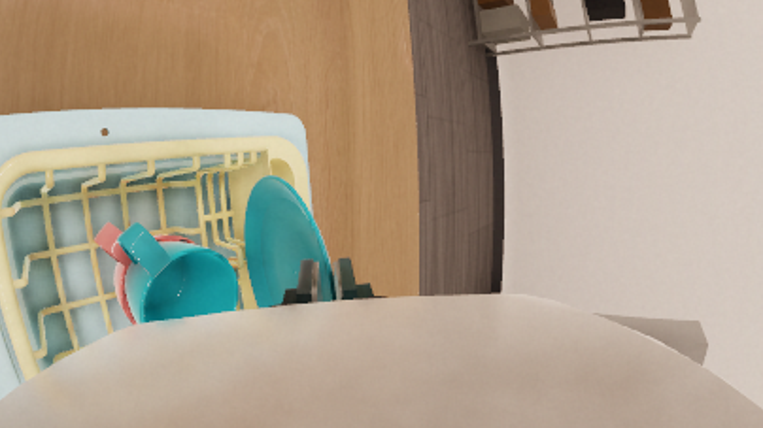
In which lateral direction, left or right, does the yellow dish rack seen at [288, 163] sit relative to the gripper?
=> Left.
Give me the depth of the yellow dish rack seen at [288, 163].
=> 228 millimeters.
